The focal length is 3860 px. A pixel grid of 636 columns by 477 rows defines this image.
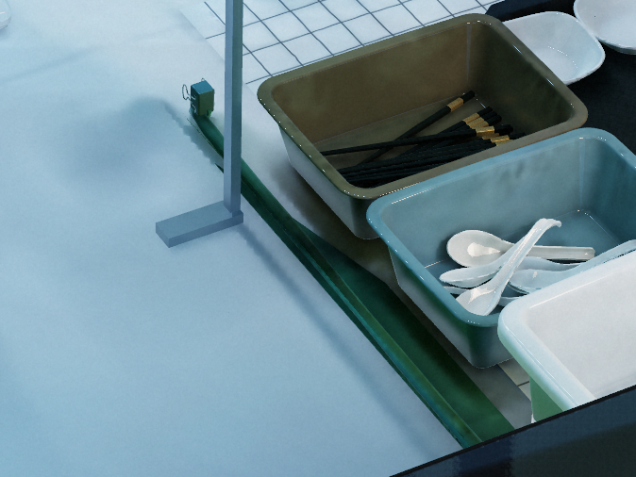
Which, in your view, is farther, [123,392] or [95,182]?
[95,182]

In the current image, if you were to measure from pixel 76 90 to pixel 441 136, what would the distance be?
1.354 ft

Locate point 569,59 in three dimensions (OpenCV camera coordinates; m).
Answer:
(0.282, -0.201, 4.324)

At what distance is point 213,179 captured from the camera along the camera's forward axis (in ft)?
13.64

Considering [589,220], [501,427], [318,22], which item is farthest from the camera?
[318,22]

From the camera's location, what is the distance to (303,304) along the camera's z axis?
13.127 ft

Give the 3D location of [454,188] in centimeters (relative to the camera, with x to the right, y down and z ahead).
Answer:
(14.2, -5.3, 402.3)

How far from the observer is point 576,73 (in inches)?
169.37

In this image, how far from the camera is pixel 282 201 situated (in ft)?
13.56

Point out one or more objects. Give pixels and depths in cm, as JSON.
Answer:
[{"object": "white spoon", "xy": [488, 292], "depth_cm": 398.8}]

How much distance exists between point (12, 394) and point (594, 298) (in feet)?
1.95

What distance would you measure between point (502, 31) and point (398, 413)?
546 mm

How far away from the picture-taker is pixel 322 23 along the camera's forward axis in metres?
4.38

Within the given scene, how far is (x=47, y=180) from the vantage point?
415.0 centimetres

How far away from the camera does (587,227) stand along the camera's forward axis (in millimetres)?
4102

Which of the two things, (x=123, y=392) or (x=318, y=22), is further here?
(x=318, y=22)

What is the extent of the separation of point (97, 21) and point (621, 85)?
599 mm

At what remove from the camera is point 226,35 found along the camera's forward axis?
3958 mm
